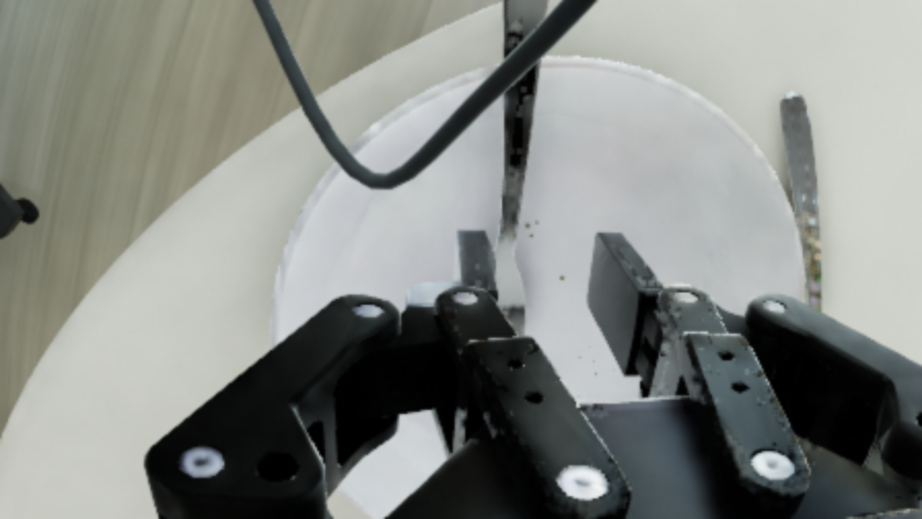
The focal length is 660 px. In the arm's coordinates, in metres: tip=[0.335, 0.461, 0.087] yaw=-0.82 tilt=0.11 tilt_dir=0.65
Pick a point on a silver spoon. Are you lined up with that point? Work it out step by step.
Silver spoon: pixel (795, 122)
Going straight down, the gripper lands at: (517, 232)
Gap right in the picture ≈ 0.120 m
Gap up in the picture ≈ 0.037 m
Picture right, in the arm's axes = (cos(yaw), sin(yaw)) = (cos(-0.82), sin(-0.82)) = (0.682, -0.731)
Picture up, in the arm's axes = (-sin(yaw), cos(yaw)) = (0.731, 0.682)
Move = gap right × picture right + gap up × picture up = 0.120 × (0.682, -0.731) + 0.037 × (0.731, 0.682) = (0.109, -0.062) m
New position = tip + move = (0.335, 0.461) + (0.109, -0.062) = (0.444, 0.399) m
Distance to move = √(0.109² + (-0.062)²) = 0.125 m
Lined up (within 0.02 m)? 0.125 ≥ 0.02, so no
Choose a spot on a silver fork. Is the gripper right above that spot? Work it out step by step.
Silver fork: pixel (523, 7)
Going straight down, the gripper lands at: (517, 232)
Gap right in the picture ≈ -0.006 m
Gap up in the picture ≈ 0.067 m
Picture right, in the arm's axes = (cos(yaw), sin(yaw)) = (cos(-0.82), sin(-0.82)) = (0.682, -0.731)
Picture up, in the arm's axes = (-sin(yaw), cos(yaw)) = (0.731, 0.682)
Move = gap right × picture right + gap up × picture up = -0.006 × (0.682, -0.731) + 0.067 × (0.731, 0.682) = (0.045, 0.050) m
New position = tip + move = (0.335, 0.461) + (0.045, 0.050) = (0.380, 0.511) m
Distance to move = √(0.045² + 0.050²) = 0.067 m
Lined up (within 0.02 m)? 0.067 ≥ 0.02, so no
